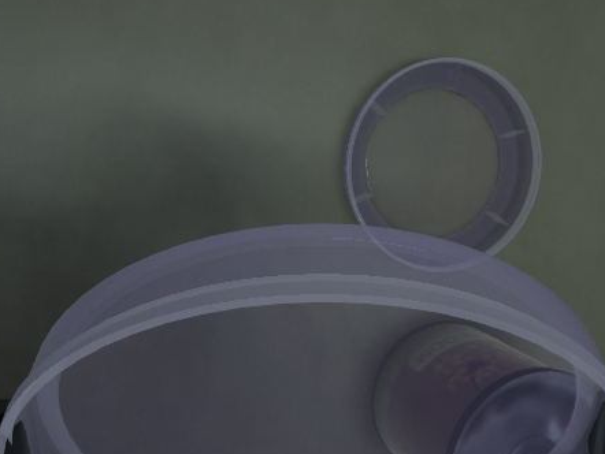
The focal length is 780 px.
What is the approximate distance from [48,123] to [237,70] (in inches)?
2.39

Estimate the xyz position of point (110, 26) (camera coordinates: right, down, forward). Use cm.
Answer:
(-5.9, -6.1, 23.6)

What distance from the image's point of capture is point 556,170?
290mm

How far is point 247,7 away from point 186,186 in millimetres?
61

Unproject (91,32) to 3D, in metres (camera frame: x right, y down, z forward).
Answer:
(-0.064, -0.059, 0.235)

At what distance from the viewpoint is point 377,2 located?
26.0cm

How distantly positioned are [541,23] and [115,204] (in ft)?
0.538

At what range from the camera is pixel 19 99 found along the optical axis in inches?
9.11

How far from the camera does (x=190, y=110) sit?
247 mm

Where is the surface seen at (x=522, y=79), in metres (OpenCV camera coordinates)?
(0.080, -0.054, 0.280)

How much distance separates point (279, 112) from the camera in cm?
25.5

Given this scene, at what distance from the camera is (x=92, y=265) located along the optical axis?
0.245m

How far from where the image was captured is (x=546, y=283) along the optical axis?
29.5 centimetres

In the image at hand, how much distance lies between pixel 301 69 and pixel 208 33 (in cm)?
3.3

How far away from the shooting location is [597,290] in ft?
0.993

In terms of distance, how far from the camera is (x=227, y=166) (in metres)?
0.253
